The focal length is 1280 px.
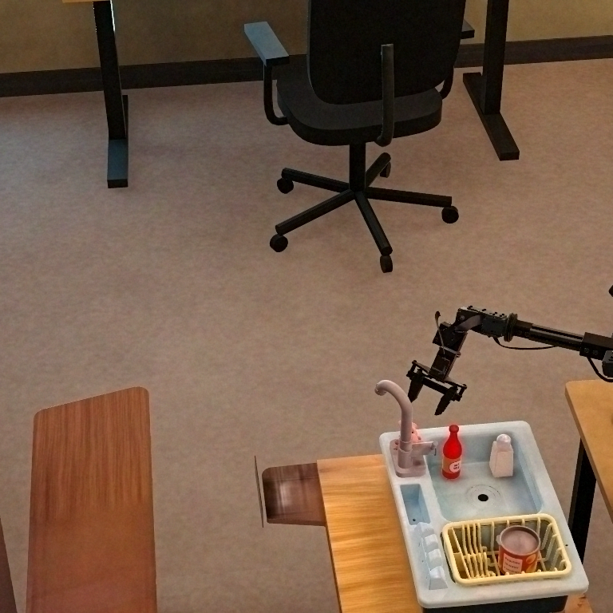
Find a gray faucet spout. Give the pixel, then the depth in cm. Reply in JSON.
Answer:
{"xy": [380, 386], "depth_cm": 214.1}

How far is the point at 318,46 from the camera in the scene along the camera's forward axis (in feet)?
11.768

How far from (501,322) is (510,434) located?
27.7cm

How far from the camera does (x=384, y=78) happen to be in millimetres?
3680

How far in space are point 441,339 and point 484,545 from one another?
0.346 metres

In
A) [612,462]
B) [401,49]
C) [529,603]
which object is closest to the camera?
[529,603]

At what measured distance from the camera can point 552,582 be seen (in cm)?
198.3

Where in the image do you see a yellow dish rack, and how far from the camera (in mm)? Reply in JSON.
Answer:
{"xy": [462, 575], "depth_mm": 2041}

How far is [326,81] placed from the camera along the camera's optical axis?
367.8cm

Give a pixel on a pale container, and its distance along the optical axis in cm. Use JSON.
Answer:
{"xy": [504, 452], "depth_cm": 221.8}

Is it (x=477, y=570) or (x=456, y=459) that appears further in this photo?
(x=456, y=459)

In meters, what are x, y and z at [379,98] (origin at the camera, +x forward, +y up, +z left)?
(3.778, 0.614, -0.216)

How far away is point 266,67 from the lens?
3836mm

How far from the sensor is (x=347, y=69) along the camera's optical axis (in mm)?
3672

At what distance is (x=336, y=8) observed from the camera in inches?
138.41

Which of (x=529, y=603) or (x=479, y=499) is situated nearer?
(x=529, y=603)

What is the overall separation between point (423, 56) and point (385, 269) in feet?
2.243

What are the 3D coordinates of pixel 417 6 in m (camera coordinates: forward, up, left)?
(3.588, 0.841, -0.310)

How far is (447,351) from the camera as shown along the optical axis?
2113mm

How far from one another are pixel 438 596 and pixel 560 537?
233 millimetres
